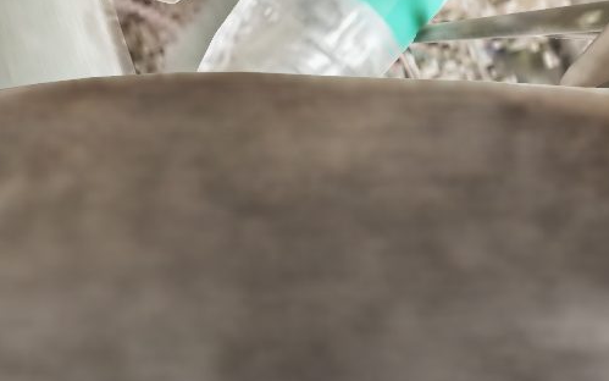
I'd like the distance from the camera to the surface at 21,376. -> Approximately 6 centimetres.
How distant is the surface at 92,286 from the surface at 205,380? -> I get 1 centimetre.
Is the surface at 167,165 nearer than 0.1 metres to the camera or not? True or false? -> True
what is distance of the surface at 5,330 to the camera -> 6 centimetres or so.
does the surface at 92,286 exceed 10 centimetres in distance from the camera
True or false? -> False
